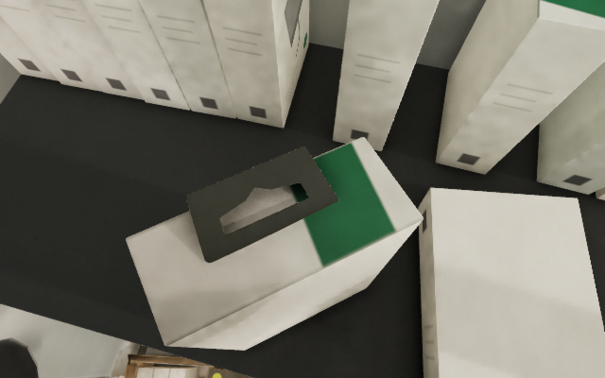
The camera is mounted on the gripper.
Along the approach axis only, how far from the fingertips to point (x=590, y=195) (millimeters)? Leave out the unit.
201
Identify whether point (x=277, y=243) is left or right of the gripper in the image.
left
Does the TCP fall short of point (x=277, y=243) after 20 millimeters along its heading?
Yes.
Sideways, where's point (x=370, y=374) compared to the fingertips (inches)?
1.6 right
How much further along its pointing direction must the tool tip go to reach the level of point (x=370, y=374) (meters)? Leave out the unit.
0.096
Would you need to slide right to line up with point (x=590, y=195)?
Yes.
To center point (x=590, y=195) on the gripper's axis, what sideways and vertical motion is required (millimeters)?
234 right, 66 down
